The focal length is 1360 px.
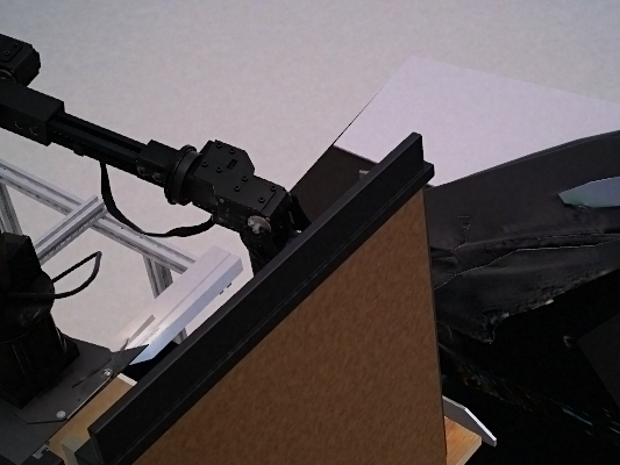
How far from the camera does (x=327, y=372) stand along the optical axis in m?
1.026

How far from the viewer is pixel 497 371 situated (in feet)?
4.888

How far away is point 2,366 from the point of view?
52.92 inches

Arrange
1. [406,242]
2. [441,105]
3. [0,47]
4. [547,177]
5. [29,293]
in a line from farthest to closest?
[441,105] > [547,177] > [29,293] > [0,47] > [406,242]

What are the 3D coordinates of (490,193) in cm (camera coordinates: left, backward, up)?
(-20.5, -154.8, 4.4)

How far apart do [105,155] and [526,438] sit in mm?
676

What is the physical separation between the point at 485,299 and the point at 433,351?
0.264m

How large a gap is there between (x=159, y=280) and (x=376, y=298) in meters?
0.613

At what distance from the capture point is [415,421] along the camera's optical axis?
3.864 feet

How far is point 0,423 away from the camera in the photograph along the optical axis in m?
1.361

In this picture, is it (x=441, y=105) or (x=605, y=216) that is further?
(x=441, y=105)

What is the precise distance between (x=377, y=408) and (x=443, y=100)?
2.455 feet

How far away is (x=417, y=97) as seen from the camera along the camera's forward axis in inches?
70.54

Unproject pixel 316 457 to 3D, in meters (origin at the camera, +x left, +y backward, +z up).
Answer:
(-0.005, -1.061, -0.176)

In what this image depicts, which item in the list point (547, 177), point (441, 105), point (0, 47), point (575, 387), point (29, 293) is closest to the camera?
point (0, 47)

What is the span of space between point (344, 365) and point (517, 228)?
513 mm

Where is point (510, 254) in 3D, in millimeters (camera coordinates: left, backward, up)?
(-215, -1459, -23)

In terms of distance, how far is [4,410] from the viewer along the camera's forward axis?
54.07 inches

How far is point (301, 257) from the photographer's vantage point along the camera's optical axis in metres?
0.941

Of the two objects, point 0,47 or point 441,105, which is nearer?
point 0,47

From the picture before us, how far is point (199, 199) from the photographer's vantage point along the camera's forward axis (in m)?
1.068

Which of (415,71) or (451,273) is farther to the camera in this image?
(415,71)

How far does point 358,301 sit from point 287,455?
0.418 feet
